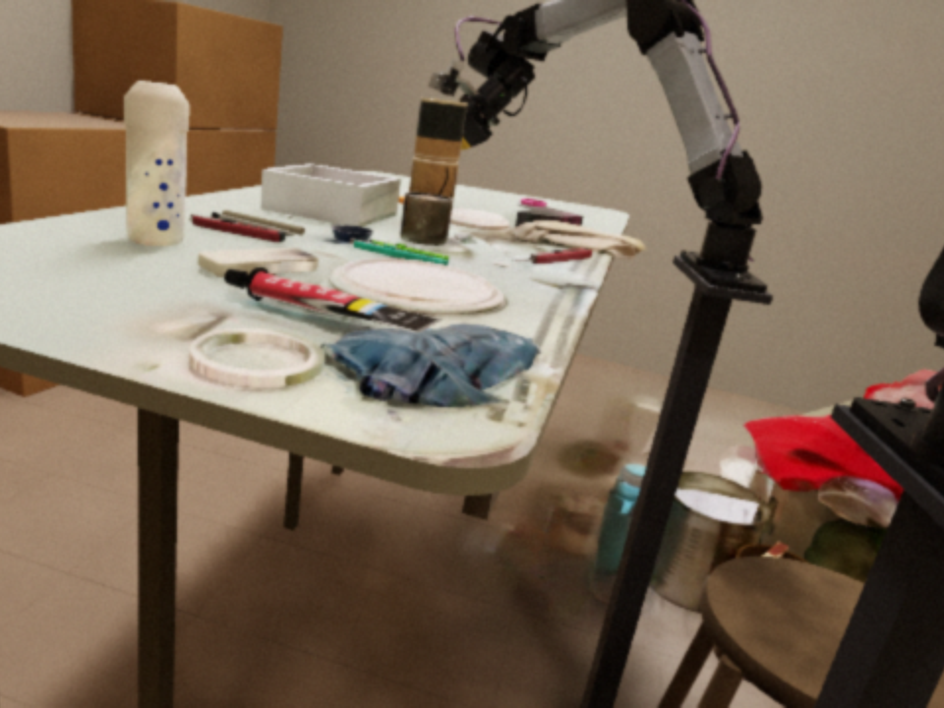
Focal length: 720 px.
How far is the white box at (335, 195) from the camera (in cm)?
113.7
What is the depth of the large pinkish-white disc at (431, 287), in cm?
74.0
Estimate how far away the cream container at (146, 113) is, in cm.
75.1
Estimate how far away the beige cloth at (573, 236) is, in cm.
109.4
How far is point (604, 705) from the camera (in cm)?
126.4
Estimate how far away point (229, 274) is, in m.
0.656
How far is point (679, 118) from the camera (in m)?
1.014
